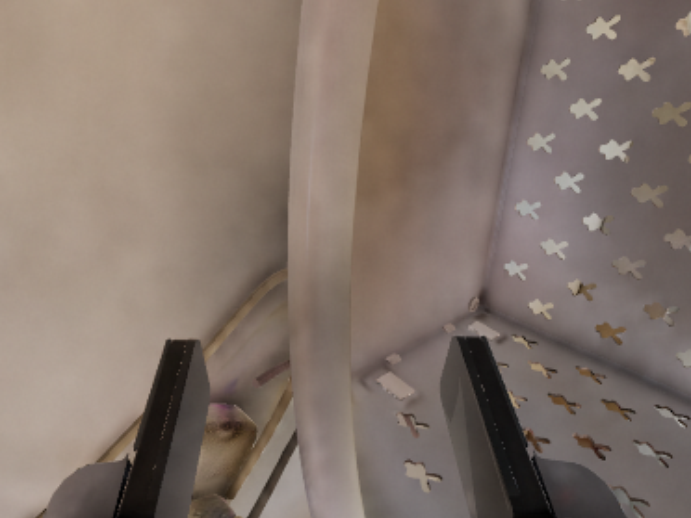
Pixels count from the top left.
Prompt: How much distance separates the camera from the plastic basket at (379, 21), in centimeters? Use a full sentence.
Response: In camera coordinates, the plastic basket at (379, 21) has a depth of 22.7 centimeters.

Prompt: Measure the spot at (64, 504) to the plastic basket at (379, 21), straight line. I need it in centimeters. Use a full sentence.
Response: The real-world distance between the spot at (64, 504) and the plastic basket at (379, 21) is approximately 23.1 centimeters.

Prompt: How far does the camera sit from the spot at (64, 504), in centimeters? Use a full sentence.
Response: The distance between the lens and the spot at (64, 504) is 7.2 centimeters.

